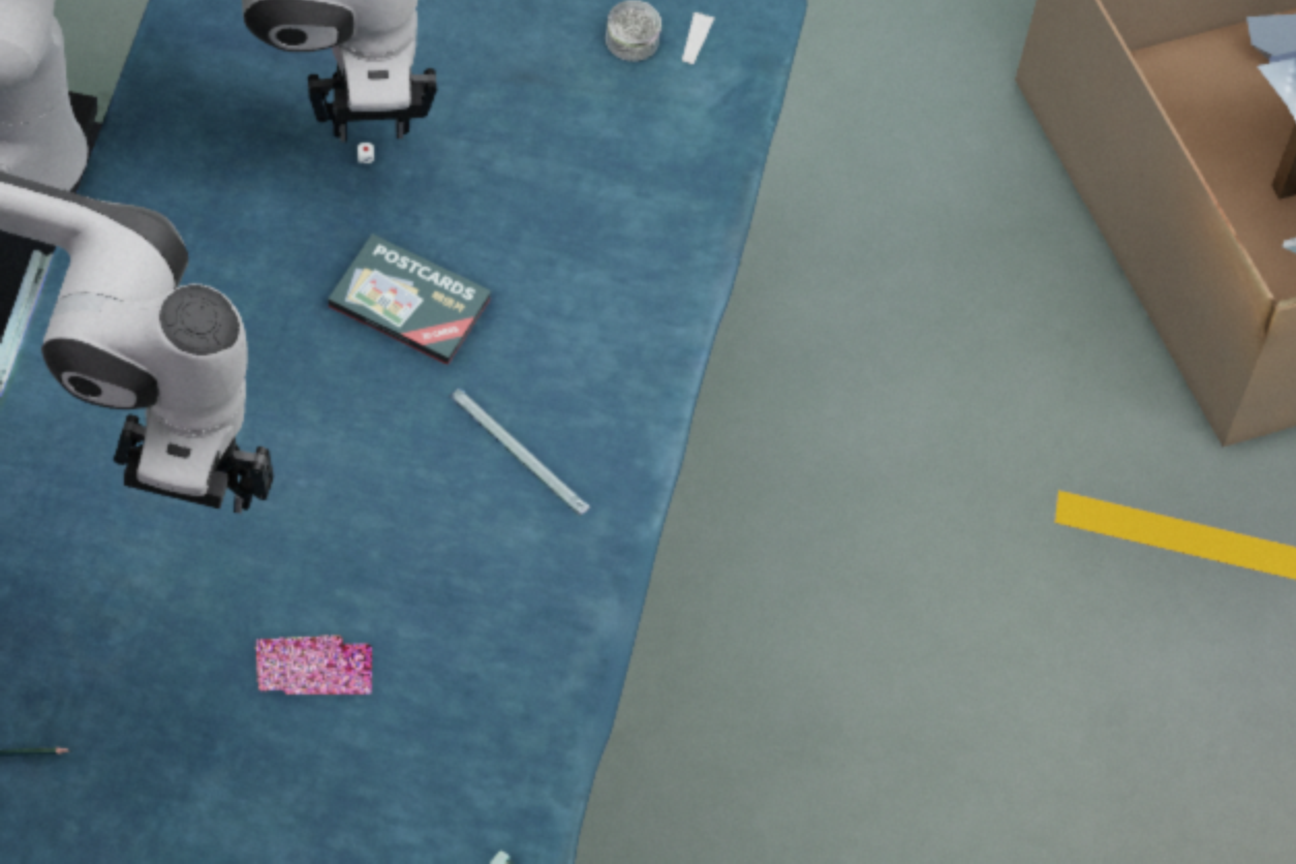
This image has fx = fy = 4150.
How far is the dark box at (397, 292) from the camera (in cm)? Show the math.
Actual span ≈ 14.8 cm
Edge pixels: (348, 268), (470, 328)
Span in the image = √((470 - 348)² + (328 - 268)²) = 136 px
Distance from the camera = focal length × actual span / span in the image = 4150 × 14.8 / 136 = 451.6 cm
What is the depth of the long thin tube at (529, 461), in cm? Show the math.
Actual span ≈ 19.6 cm
Edge pixels: (452, 390), (584, 511)
Span in the image = √((584 - 452)² + (511 - 390)²) = 179 px
Distance from the camera = focal length × actual span / span in the image = 4150 × 19.6 / 179 = 454.4 cm
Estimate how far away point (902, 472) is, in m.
5.203
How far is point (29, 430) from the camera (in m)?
4.293
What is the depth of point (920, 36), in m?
5.554
